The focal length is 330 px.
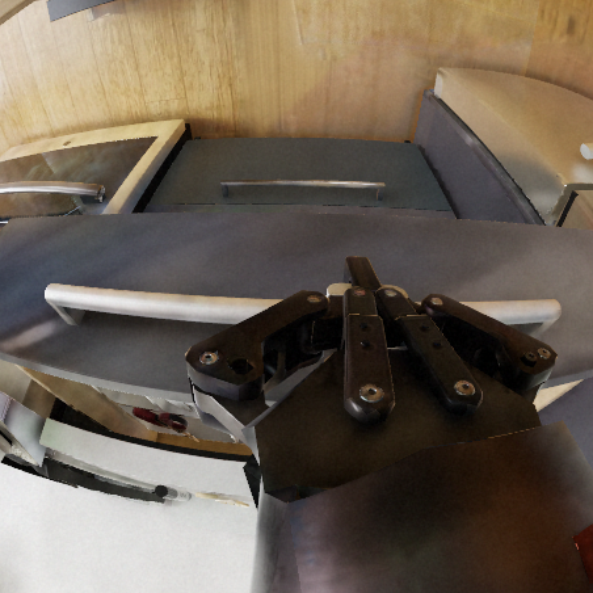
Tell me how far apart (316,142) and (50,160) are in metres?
0.773

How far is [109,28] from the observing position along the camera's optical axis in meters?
0.576

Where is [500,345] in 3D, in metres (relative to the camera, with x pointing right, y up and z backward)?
(0.072, -0.019, -0.100)

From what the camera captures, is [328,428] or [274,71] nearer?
[328,428]

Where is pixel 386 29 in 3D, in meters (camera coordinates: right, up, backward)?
(0.244, 0.668, -0.614)

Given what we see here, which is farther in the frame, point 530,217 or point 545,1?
point 545,1

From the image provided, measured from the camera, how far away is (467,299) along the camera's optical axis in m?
0.210

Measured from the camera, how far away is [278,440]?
69 mm

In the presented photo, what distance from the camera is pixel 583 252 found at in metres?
0.240

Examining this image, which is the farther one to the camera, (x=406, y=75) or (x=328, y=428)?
(x=406, y=75)

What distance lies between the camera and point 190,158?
0.757 meters

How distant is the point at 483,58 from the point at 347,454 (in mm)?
1031

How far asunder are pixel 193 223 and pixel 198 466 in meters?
0.263

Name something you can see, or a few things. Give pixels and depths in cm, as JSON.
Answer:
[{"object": "drawer", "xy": [280, 184], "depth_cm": 61.9}]

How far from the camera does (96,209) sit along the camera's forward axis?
539mm

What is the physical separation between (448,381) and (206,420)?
2.79 inches

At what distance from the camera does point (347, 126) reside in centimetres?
85.5

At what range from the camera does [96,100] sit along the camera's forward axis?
2.472 ft
